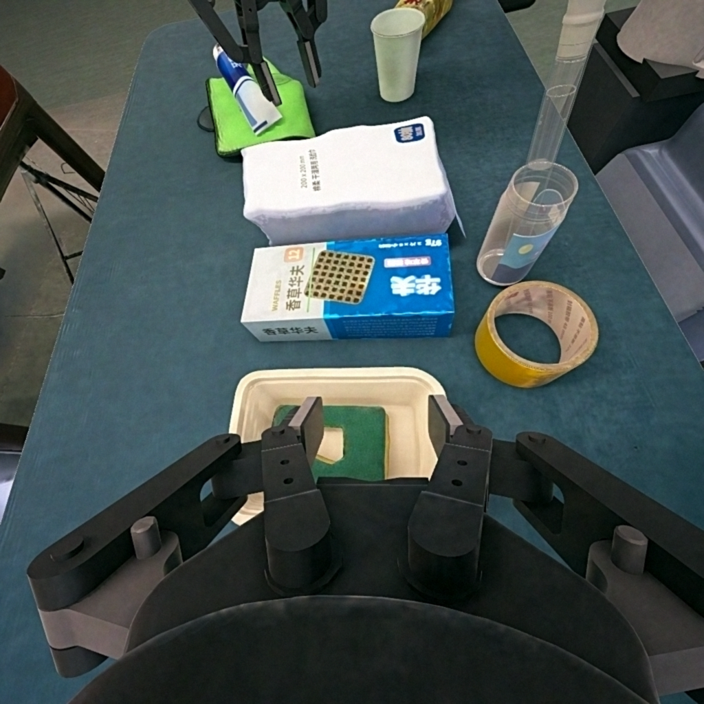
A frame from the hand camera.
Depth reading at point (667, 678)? Roughly 4.9 centimeters.
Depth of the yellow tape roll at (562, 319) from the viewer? Its depth is about 29.9 centimeters.
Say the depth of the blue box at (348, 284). Looks like 30.9 centimeters.
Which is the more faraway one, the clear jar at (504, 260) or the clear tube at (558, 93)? The clear jar, I'd say.
